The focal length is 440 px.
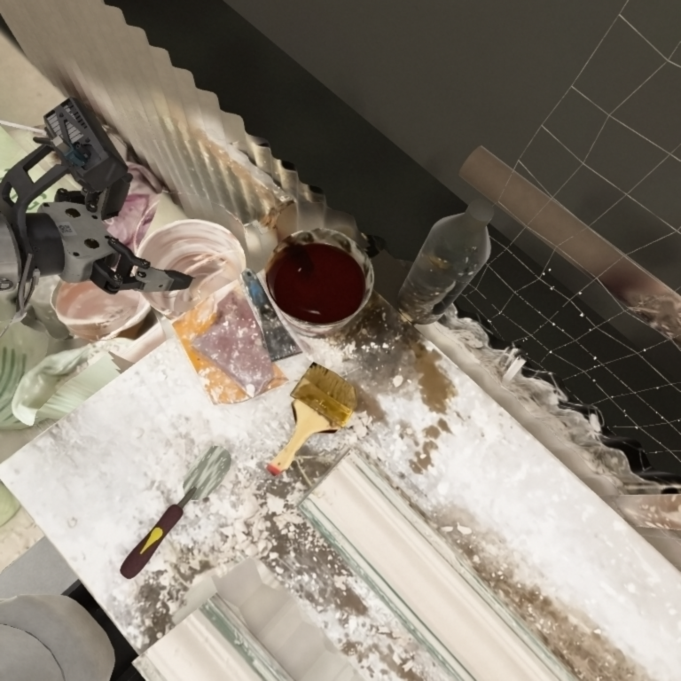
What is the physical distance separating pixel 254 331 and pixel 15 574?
856mm

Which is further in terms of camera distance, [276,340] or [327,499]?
[276,340]

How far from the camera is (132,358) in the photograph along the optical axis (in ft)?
4.837

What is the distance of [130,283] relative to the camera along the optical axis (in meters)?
0.427

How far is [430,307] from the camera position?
0.710m

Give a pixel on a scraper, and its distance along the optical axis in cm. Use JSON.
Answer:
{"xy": [202, 483], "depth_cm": 65.7}

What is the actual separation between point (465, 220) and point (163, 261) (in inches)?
32.46

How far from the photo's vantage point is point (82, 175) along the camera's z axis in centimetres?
34.5

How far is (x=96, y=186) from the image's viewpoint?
0.361 m

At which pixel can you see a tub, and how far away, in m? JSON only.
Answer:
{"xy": [329, 266], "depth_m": 0.763}

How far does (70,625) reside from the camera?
1.868 ft

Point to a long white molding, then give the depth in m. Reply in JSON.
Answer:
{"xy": [440, 590], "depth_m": 0.620}

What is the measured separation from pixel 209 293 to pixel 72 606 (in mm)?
794

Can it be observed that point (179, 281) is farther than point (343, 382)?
No

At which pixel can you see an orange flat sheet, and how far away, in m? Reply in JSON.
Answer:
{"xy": [221, 391], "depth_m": 0.706}

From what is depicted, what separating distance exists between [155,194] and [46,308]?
23.33 inches

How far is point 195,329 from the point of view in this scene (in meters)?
0.736

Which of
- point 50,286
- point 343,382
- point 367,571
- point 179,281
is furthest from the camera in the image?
point 50,286

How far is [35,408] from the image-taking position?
3.382 feet

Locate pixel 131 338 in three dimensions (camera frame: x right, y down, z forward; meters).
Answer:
(-0.619, -0.007, 1.308)

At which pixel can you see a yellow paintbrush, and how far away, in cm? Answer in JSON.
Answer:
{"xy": [330, 406], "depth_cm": 70.3}

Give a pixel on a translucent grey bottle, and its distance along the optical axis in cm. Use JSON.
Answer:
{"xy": [438, 262], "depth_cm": 59.9}

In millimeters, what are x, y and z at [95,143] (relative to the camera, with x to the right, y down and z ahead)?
(-191, -153, 343)
